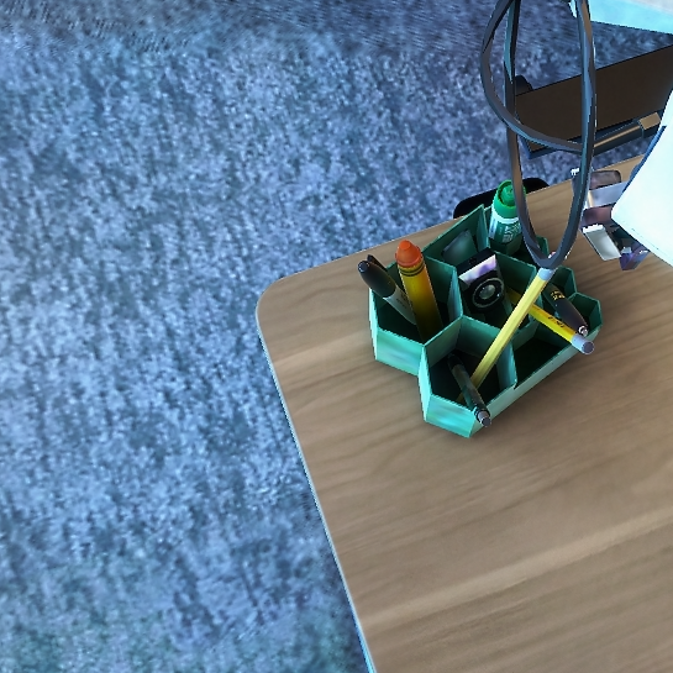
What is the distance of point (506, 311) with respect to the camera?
102.6 cm

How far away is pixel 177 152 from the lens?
187.4 cm

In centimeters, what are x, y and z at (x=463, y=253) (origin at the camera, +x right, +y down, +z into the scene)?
(8.1, -5.3, 104.6)

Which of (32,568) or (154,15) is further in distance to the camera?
(154,15)

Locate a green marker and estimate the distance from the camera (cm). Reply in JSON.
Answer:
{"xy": [503, 234], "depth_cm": 100.9}

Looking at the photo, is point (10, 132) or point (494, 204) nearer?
point (494, 204)

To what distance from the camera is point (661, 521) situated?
1032 millimetres

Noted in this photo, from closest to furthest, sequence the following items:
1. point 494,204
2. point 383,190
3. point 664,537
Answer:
point 494,204 < point 664,537 < point 383,190

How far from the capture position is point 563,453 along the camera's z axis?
104.3 cm

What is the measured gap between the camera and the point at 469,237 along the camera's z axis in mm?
1038

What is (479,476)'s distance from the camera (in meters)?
1.041

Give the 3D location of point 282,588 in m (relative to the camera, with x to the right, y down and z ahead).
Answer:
(-0.059, 0.271, 1.763)

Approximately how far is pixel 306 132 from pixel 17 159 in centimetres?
33.3

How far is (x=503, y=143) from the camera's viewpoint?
1869 mm

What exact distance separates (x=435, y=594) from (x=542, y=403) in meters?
0.140

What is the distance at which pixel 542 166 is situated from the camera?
1862 millimetres

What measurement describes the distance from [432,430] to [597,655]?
0.173m

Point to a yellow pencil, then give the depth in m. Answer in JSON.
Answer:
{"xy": [529, 303], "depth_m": 0.936}

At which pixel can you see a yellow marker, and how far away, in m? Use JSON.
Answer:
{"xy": [414, 257], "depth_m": 0.964}

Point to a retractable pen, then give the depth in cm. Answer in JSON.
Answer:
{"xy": [459, 372], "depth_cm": 100.7}

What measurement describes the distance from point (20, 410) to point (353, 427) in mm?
844
